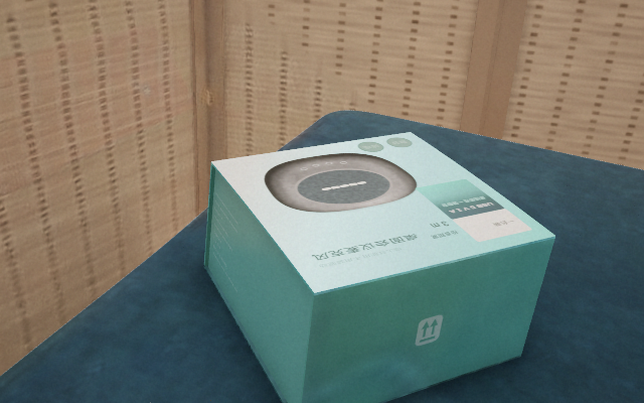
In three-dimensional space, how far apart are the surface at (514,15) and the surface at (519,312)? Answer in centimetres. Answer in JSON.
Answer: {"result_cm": 73.6}
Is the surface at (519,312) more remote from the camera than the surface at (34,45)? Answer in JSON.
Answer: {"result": false}
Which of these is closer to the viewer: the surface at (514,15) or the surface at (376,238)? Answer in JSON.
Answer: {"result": "surface at (376,238)"}
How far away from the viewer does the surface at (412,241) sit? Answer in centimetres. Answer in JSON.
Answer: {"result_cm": 37.9}
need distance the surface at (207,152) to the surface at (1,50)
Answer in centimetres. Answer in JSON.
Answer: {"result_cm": 44.7}
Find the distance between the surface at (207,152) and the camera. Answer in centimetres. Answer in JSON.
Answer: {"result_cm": 125.2}
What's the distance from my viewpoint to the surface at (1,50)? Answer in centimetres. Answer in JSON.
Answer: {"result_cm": 87.0}
